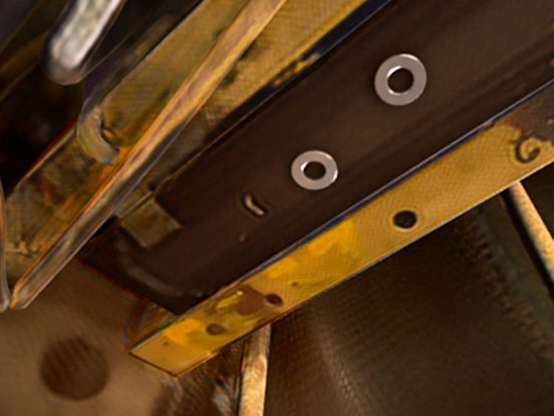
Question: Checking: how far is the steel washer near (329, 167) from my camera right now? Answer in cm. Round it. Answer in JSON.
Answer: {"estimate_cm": 23}

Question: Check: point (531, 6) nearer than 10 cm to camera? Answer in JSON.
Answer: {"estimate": false}

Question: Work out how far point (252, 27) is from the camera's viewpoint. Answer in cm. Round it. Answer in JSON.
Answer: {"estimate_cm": 17}

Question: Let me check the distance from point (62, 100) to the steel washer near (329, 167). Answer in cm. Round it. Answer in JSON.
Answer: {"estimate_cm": 32}

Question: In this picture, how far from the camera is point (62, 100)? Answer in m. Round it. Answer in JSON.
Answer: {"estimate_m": 0.45}

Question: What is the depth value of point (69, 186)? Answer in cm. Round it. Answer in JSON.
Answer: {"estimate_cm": 26}

